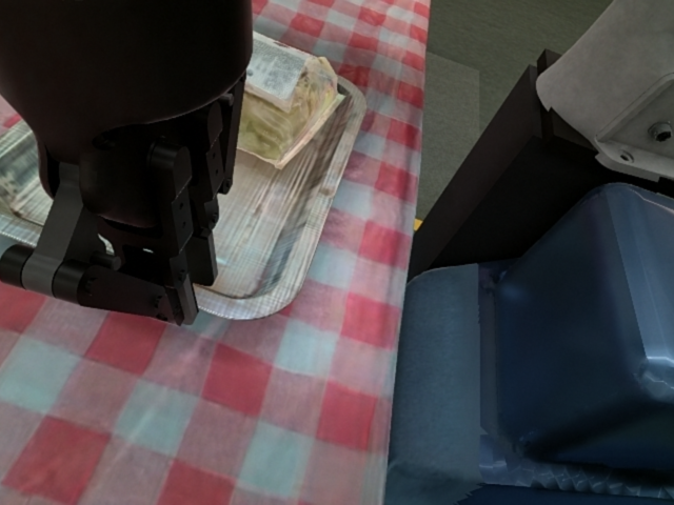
What is the distance between the camera and point (533, 84)? Reply in plain English.
I'd estimate 536 millimeters.

Which one is deeper in the image, point (350, 122) or point (176, 294)? Reply in plain English.
I'd go with point (350, 122).

I'd like the distance from the camera to point (549, 433). Reply in plain English.
382 millimeters or so.

distance camera point (313, 250)
Reply in plain English.
269 millimeters.

How far does the camera sit from point (606, 217)? Reply in plain English.
Looks like 396 millimeters.

What's the depth to point (663, 394)? Reply in plain English.
Roughly 305 millimeters.

